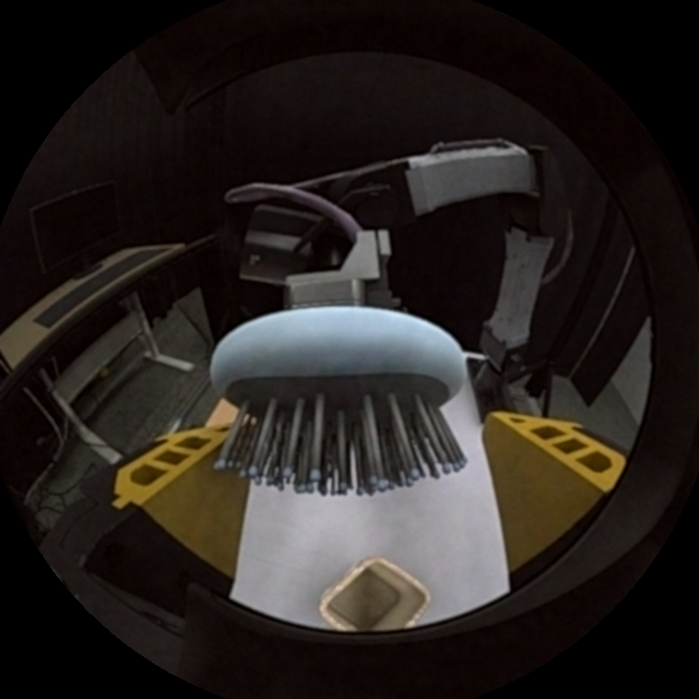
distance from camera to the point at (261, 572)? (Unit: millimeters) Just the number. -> 217
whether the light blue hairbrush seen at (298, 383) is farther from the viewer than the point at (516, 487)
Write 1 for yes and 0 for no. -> 0
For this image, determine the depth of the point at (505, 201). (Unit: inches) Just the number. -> 10.7
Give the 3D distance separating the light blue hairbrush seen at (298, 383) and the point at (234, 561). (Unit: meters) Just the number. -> 0.082
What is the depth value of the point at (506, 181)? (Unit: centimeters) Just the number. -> 20.4
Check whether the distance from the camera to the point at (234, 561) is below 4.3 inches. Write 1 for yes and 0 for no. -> 1
